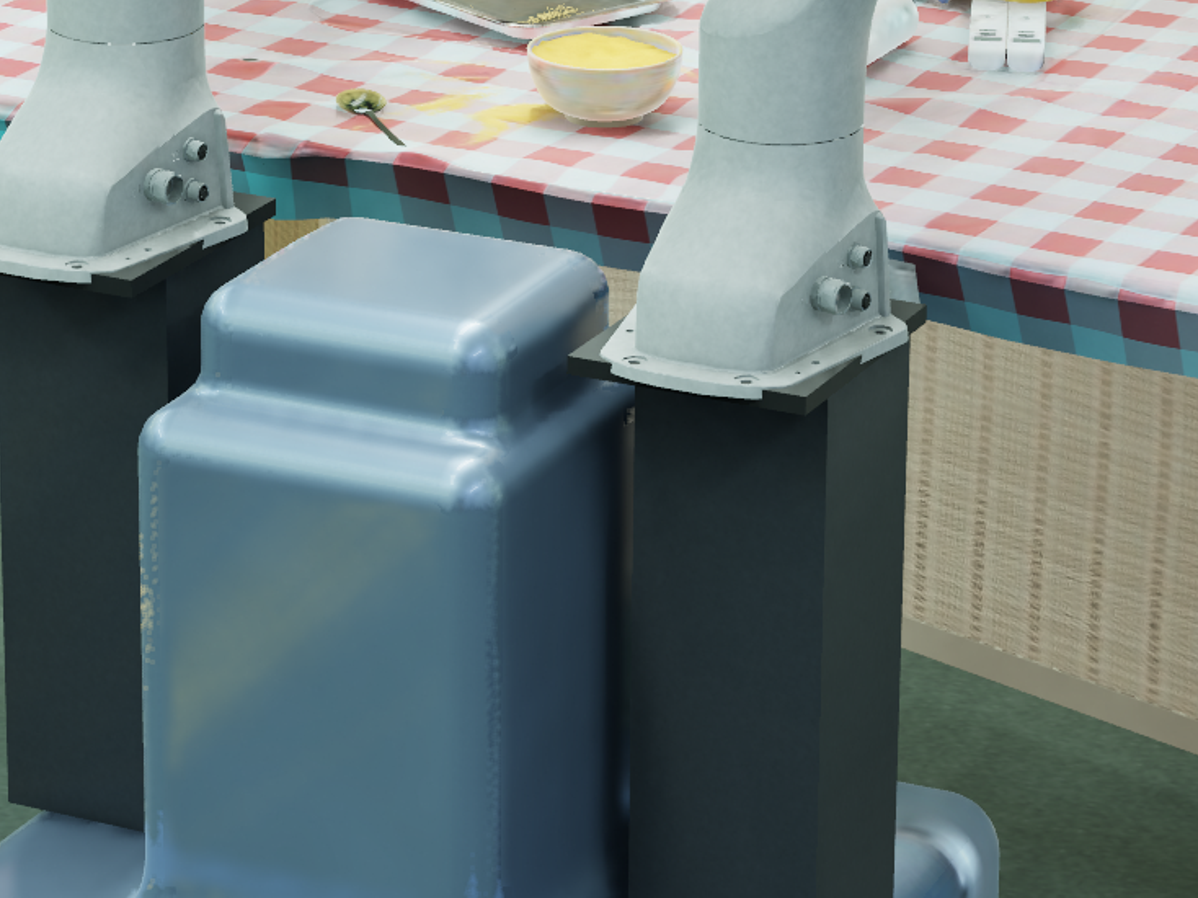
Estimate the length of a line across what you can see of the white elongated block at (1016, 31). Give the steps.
Real span ≈ 5.8 cm
Endpoints: (969, 29), (1044, 33)
Span in the image = √((1044 − 969)² + (33 − 29)²) = 75 px
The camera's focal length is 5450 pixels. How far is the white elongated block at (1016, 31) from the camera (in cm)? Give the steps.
Depth = focal length × real span ÷ span in the image = 5450 × 5.8 ÷ 75 = 421.5 cm
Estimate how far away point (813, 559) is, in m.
3.615
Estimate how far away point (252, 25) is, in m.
4.333
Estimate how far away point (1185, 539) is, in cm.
468.1
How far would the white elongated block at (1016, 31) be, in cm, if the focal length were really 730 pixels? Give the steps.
Depth = focal length × real span ÷ span in the image = 730 × 5.8 ÷ 75 = 56.5 cm
